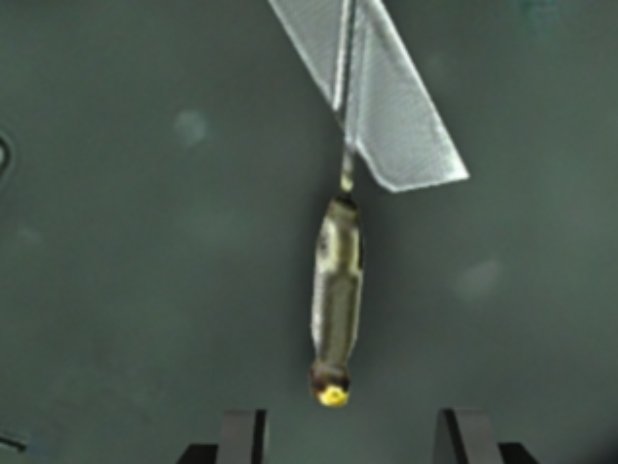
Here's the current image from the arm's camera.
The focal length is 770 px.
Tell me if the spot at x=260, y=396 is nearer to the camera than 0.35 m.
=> yes
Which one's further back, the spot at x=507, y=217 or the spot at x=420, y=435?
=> Between the spot at x=507, y=217 and the spot at x=420, y=435, the more distant from the lens is the spot at x=420, y=435.
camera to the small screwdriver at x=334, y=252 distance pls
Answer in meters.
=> The range from the camera to the small screwdriver at x=334, y=252 is 0.155 m.
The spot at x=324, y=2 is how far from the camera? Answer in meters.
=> The z-distance from the camera to the spot at x=324, y=2 is 0.139 m.
